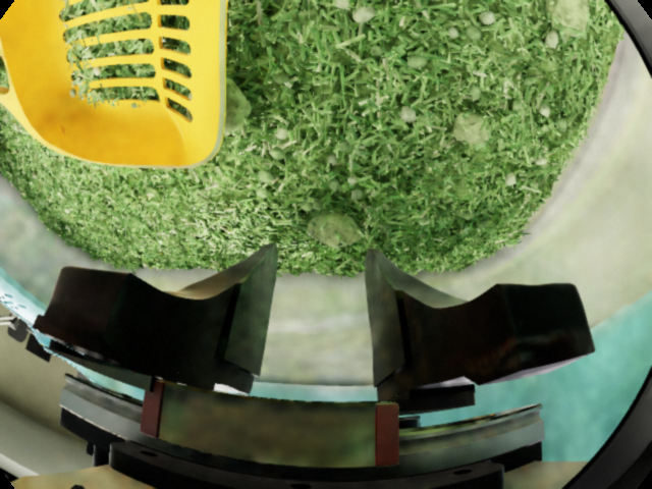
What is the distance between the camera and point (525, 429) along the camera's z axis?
2.6cm

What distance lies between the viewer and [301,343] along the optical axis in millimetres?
179

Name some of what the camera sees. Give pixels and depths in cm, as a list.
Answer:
- yellow-orange litter scoop (110,139): 8.6 cm

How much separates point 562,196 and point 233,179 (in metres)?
0.18

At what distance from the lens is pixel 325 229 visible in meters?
0.13

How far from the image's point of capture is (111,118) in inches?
3.46

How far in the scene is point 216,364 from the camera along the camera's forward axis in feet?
0.23

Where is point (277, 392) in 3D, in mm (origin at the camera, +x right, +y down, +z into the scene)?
(-32, 97, 159)

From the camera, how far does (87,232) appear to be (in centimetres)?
16.8

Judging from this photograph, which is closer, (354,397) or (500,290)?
(500,290)

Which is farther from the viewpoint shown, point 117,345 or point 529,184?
point 529,184

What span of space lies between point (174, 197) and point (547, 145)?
20.1cm

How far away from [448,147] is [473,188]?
0.102 feet

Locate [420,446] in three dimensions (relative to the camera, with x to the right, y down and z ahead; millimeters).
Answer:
(13, 27, 28)

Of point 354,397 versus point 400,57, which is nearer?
point 400,57

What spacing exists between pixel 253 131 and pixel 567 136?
14.5 cm

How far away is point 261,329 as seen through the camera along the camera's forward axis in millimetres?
116

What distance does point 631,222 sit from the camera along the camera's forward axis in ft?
0.23
